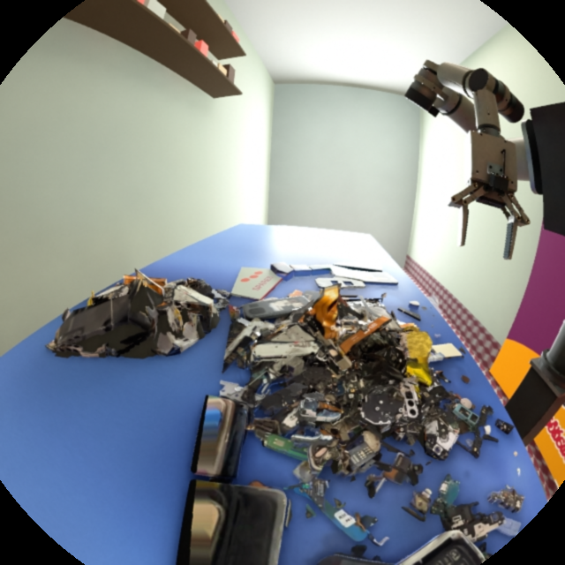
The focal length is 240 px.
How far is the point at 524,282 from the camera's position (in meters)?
0.93

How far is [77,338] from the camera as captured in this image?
9.34 inches

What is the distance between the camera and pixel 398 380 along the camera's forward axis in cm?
20.6

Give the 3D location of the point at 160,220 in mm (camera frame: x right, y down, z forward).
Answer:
(-633, -322, 1090)

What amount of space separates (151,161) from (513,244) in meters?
1.30

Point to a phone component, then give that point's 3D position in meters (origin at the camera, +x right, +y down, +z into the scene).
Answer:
(335, 355), at (0.057, 0.078, 0.241)

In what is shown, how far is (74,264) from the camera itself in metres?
0.61

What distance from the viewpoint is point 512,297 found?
1.05m

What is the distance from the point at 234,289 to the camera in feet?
1.50

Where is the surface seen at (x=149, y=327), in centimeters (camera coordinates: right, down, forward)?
(-17.2, 5.9, 27.1)

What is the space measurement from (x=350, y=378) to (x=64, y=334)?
38.8cm

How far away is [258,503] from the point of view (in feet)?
0.37

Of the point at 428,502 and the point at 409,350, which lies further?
the point at 409,350

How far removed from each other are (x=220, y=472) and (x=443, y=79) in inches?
29.47

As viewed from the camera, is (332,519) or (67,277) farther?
(67,277)

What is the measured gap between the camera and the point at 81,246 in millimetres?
631

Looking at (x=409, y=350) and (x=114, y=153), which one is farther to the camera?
(x=114, y=153)

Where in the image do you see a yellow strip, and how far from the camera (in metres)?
(417, 352), 0.241 metres

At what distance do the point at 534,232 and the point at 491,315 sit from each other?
695 millimetres
